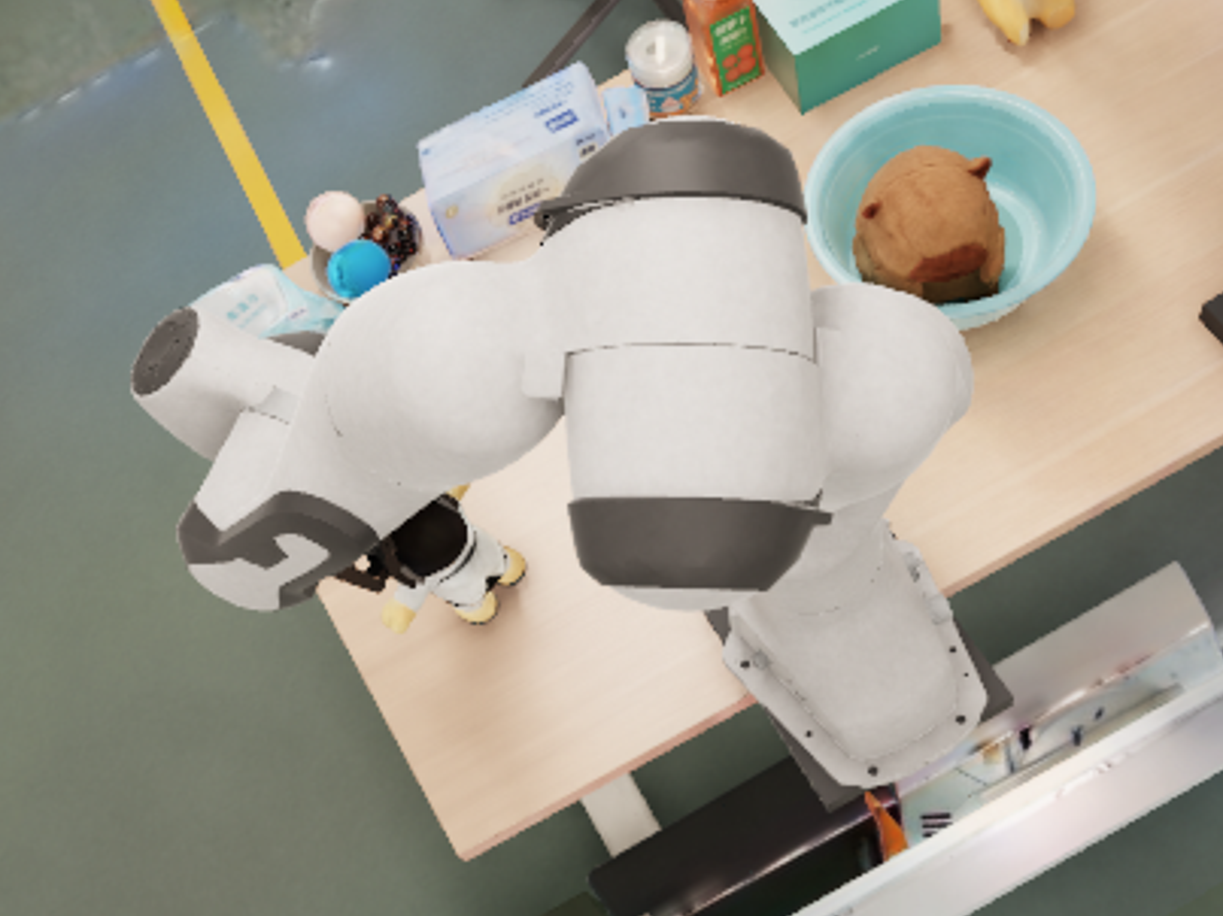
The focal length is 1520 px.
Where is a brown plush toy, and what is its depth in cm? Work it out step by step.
Location: (939, 244)
Endpoints: (856, 224), (1001, 224)
Size in the image = 1001 − 856 = 145 px
Physical size ≈ 11.7 cm
Depth = focal length × physical size ÷ size in the image = 1520 × 11.7 ÷ 145 = 122.6 cm
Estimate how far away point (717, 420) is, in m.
0.625
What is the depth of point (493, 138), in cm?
150.1
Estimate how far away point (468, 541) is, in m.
1.285
